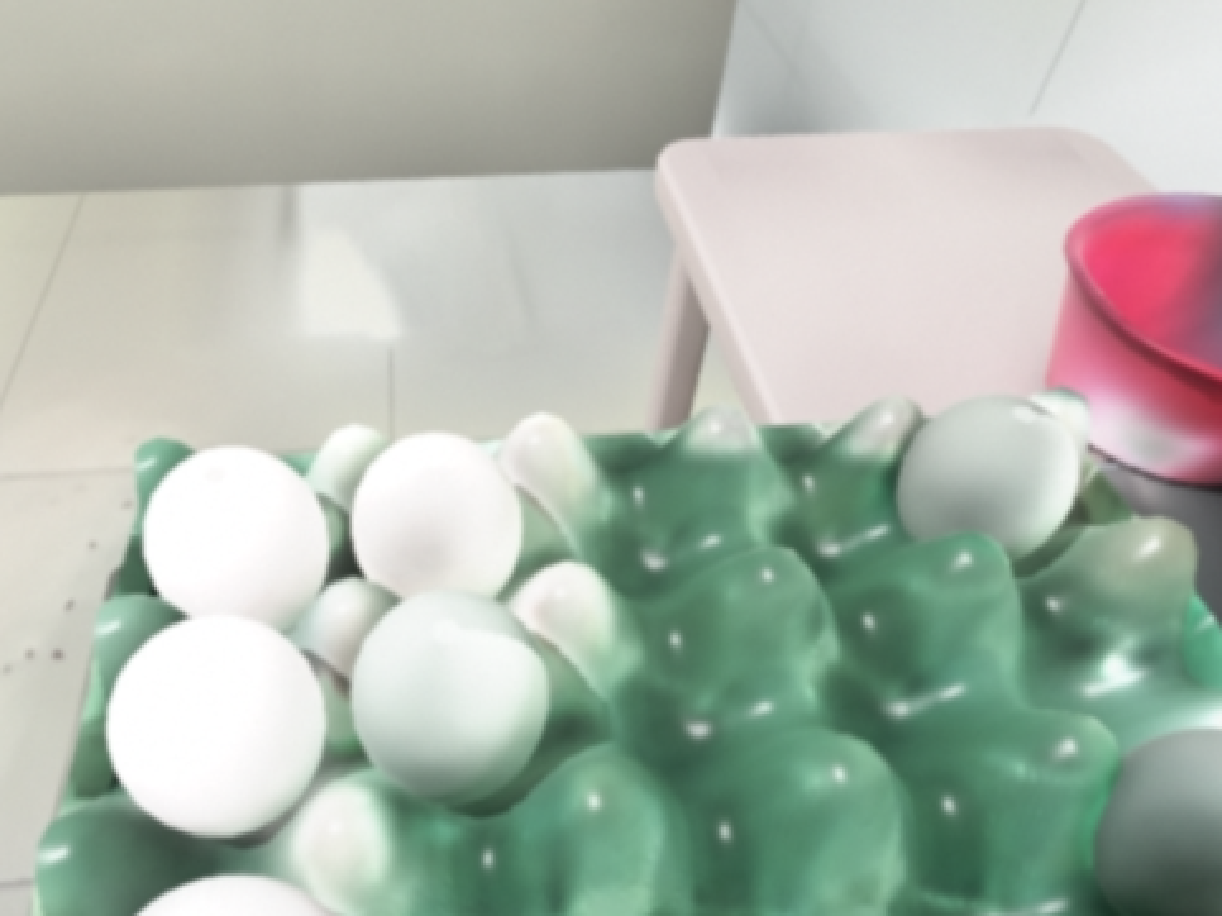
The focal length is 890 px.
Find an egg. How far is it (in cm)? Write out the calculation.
Location: (246, 745)
Endpoints: (217, 615), (217, 834)
Size in the image = 834 - 615 = 219 px
Actual size ~ 4.4 cm
Depth = focal length * actual size / size in the image = 890 * 4.4 / 219 = 17.9 cm
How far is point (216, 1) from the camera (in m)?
1.604
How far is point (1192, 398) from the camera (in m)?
0.332
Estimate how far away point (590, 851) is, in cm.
17.2
